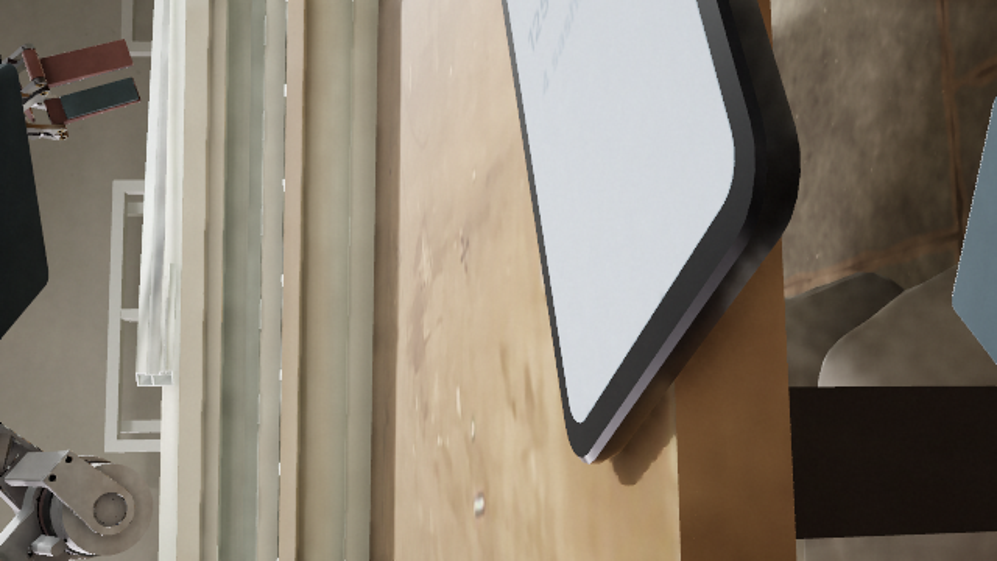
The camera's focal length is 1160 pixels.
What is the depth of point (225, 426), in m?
0.50
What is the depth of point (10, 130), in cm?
9.1
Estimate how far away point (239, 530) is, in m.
0.50
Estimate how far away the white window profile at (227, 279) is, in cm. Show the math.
Physical size ≈ 4.1 cm
Edge pixels: (181, 279), (281, 281)
Size in pixels = sqrt((281 - 181)^2 + (281 - 279)^2) = 100 px
Distance = focal length * physical size / size in pixels = 1160 * 4.1 / 100 = 47.6 cm
